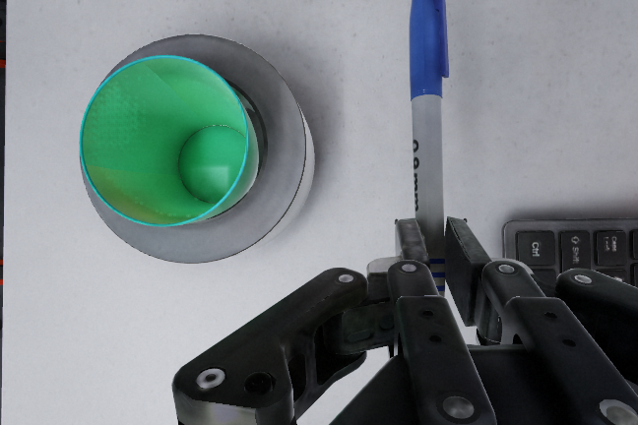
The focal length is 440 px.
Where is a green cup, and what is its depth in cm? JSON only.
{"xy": [163, 149], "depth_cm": 26.0}
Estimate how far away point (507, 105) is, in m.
0.268
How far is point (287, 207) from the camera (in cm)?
22.3
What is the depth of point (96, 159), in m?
0.207
